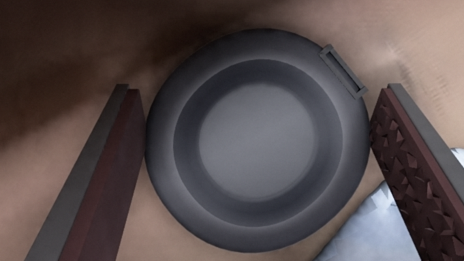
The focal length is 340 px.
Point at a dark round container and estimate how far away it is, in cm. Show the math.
Position in the image: (245, 106)
Edge pixels: (169, 212), (348, 66)
Size in pixels = √((348 - 169)² + (212 - 66)²) = 231 px
True size ≈ 6.8 cm
Distance = focal length · true size / size in pixels = 340 · 6.8 / 231 = 10.0 cm
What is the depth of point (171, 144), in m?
0.099
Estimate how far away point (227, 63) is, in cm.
9.9
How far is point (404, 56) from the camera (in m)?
0.118
